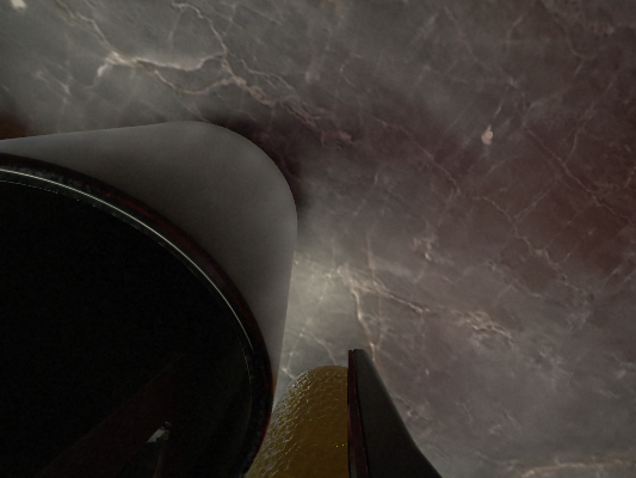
Tell me if the surface at (430,2) is nearer to the camera than 9 centimetres.
Nope
Tell me if the surface at (264,40) is nearer to the camera than 5.6 centimetres.
Nope
Tell me if the surface at (226,157) is nearer to the camera than 4 centimetres.
Nope
Tell me if the surface at (359,181) is nearer to the camera than 28 centimetres.
Yep
Tell me if the surface at (265,311) is nearer to the camera than 4 centimetres.
Nope
